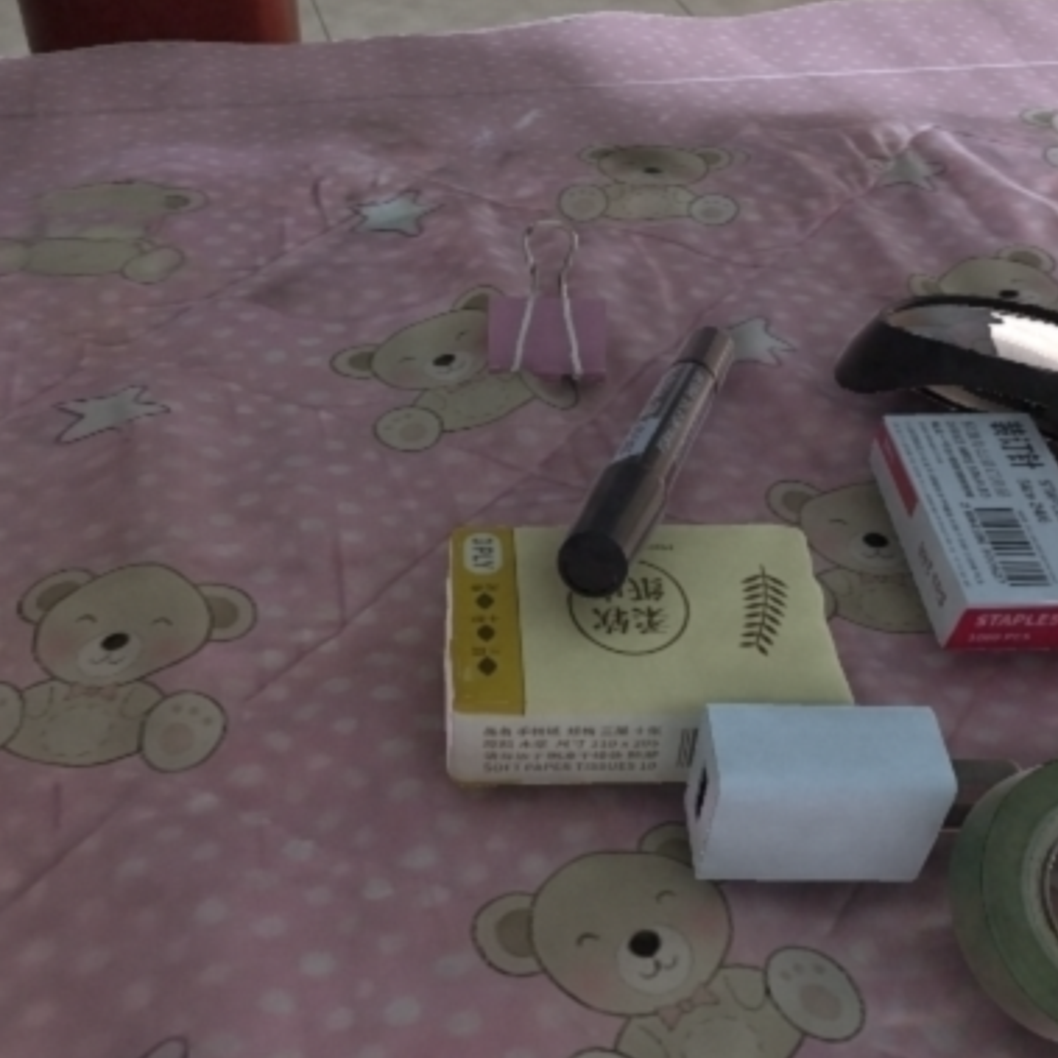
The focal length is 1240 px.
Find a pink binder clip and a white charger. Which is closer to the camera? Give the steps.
Pink binder clip: at (537, 341), depth ~ 33.5 cm
White charger: at (847, 763), depth ~ 21.2 cm
Comparison: 21.2 < 33.5
Answer: white charger
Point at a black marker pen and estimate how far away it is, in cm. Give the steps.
Position in the image: (679, 428)
Edge pixels: (645, 407), (695, 435)
Apparent size = sqrt((695 - 645)**2 + (435 - 407)**2) = 57 px
True size ~ 1.3 cm
Distance from the camera = focal length * true size / apparent size = 1240 * 1.3 / 57 = 28.3 cm
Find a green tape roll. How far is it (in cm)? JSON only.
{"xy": [1053, 1000], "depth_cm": 19.9}
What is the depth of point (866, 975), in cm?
22.1
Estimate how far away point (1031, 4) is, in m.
0.550
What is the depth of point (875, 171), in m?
0.427
